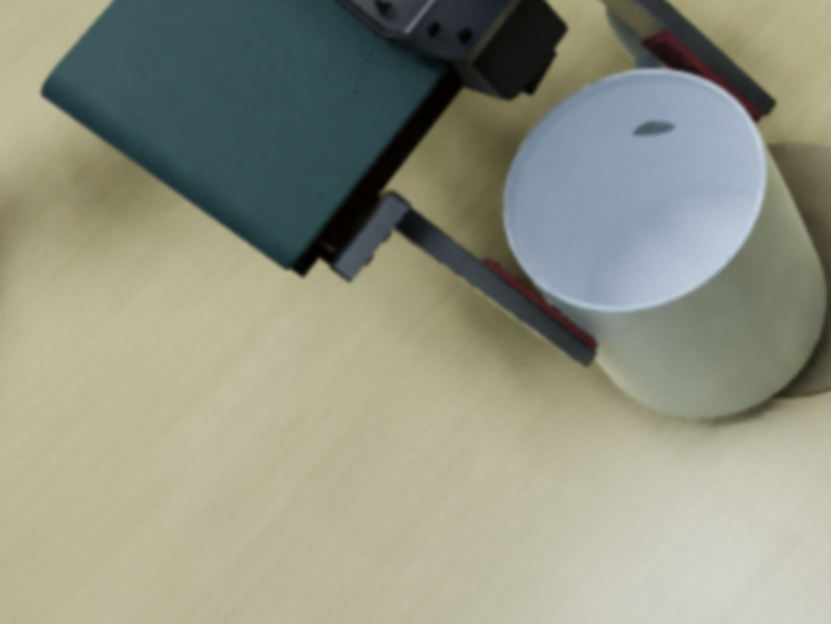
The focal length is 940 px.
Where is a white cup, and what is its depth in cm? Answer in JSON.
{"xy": [642, 220], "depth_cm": 36.0}
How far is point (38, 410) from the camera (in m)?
0.468
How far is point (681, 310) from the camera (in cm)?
25.0
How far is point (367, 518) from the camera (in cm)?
36.7
